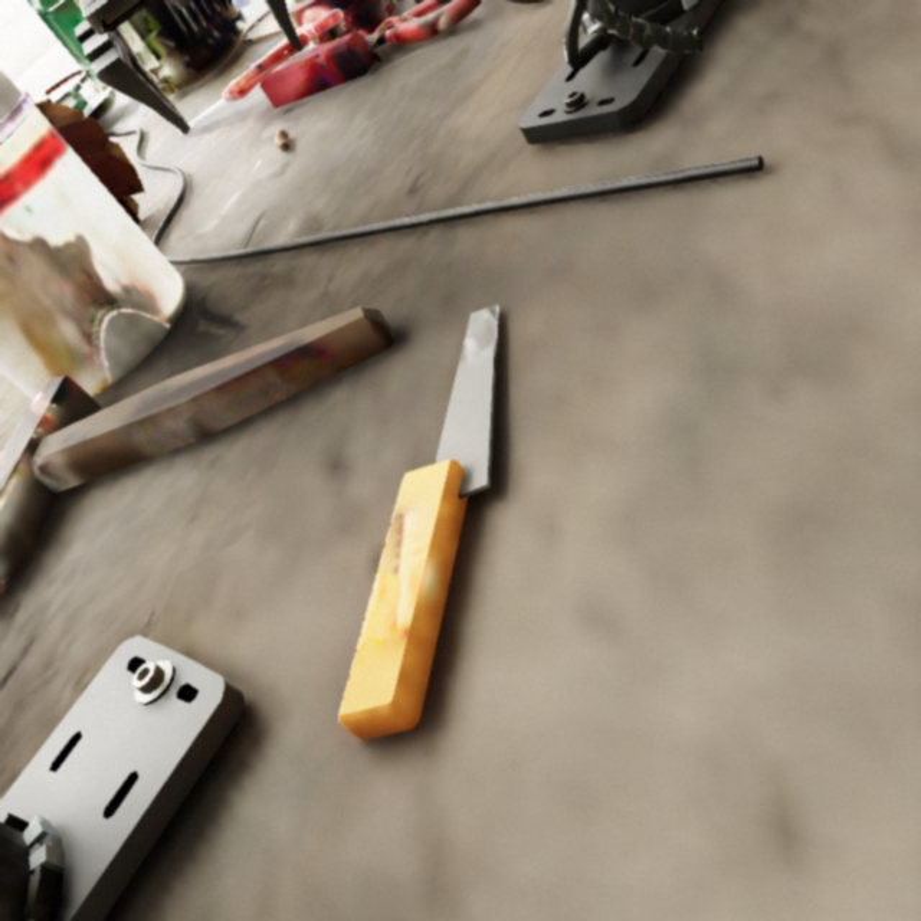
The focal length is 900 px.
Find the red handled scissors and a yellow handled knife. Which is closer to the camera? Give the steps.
Red handled scissors: at (269, 61), depth ≈ 66.6 cm
Yellow handled knife: at (429, 540), depth ≈ 28.6 cm
Compare the depths: 28.6 < 66.6
Closer: yellow handled knife
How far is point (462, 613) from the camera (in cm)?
27.6
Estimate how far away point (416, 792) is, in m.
0.242
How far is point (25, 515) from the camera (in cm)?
44.7
